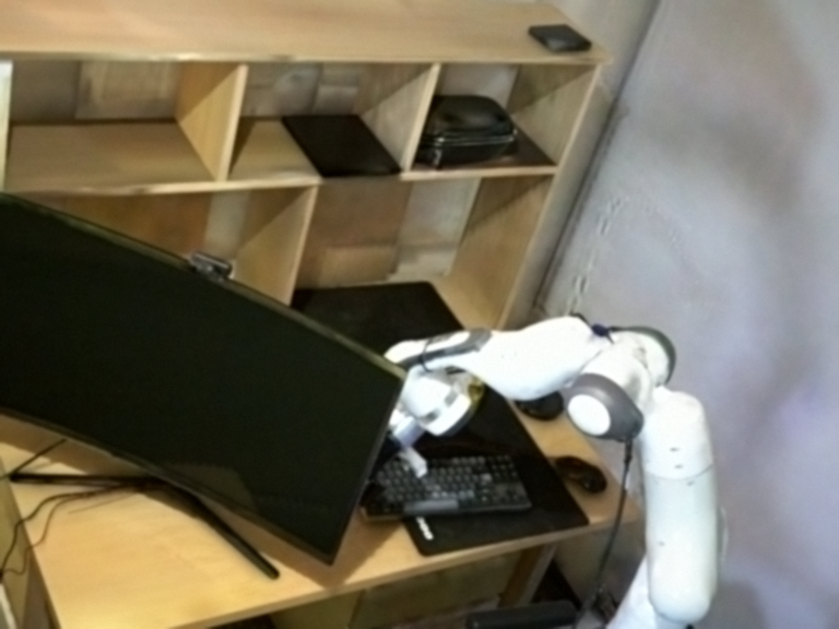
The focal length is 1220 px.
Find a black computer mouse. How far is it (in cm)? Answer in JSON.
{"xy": [587, 476], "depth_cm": 257.7}
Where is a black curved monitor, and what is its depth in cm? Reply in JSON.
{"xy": [296, 398], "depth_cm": 197.6}
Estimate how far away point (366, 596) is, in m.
2.643
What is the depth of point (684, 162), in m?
2.833
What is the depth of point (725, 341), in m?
2.774
